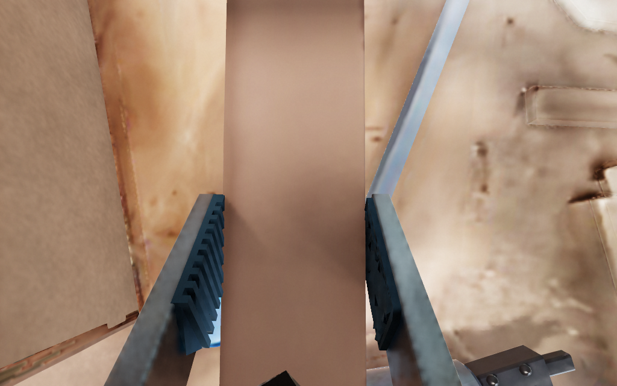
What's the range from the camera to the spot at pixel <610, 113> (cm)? Somewhere near 34 cm.
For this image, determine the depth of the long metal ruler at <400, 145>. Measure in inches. Roughly 14 in.
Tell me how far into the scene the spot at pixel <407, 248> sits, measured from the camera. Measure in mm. Roughly 82 mm.
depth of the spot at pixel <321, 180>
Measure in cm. About 10 cm.
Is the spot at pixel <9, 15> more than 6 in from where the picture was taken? Yes.
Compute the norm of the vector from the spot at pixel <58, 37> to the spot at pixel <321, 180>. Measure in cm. Best guess: 37 cm.
